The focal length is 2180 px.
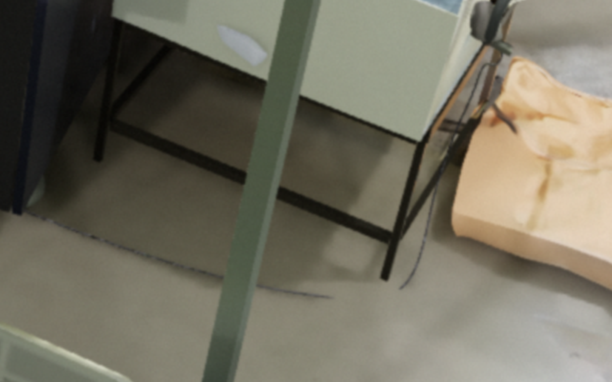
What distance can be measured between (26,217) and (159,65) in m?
0.51

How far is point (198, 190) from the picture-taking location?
4.65 meters

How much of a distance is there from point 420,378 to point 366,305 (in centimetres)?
21.8

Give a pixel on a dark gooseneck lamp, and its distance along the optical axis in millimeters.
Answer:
(486, 26), 4196 millimeters

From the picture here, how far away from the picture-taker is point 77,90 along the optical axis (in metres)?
4.57

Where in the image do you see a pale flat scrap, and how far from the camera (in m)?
(244, 46), 4.286 m

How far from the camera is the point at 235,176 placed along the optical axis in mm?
4530

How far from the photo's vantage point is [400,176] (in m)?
4.82

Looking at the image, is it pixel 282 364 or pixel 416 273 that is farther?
pixel 416 273

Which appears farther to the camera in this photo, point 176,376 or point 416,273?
point 416,273

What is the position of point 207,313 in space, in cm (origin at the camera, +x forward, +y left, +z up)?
(436.6, 19.7, -24.5)

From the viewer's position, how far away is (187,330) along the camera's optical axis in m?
4.32

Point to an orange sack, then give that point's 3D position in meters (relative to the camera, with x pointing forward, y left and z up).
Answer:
(538, 164), at (4.779, -0.510, 0.059)

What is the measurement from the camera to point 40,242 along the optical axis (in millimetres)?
4436

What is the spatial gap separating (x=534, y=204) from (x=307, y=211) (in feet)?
1.59

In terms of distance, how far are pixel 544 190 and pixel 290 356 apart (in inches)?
29.04

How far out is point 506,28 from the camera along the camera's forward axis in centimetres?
479.6

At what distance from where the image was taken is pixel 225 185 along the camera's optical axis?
4.68 m

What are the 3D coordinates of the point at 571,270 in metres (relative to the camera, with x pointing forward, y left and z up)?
(4.659, -0.566, -0.170)
